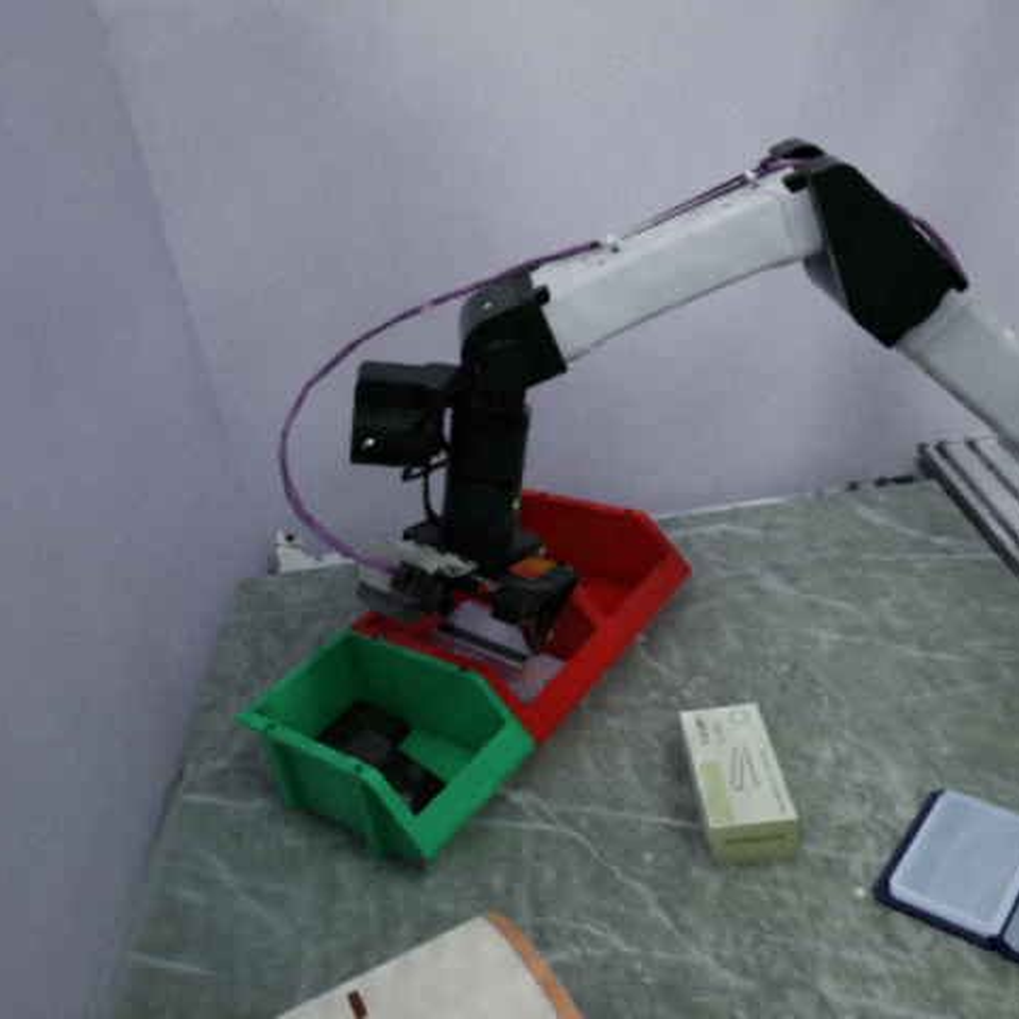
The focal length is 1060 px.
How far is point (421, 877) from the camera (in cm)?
73.5
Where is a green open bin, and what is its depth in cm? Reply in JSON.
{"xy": [482, 752], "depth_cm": 76.1}
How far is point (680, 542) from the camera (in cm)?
103.7
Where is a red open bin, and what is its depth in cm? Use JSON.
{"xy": [595, 648], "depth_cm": 84.9}
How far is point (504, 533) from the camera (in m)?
0.774
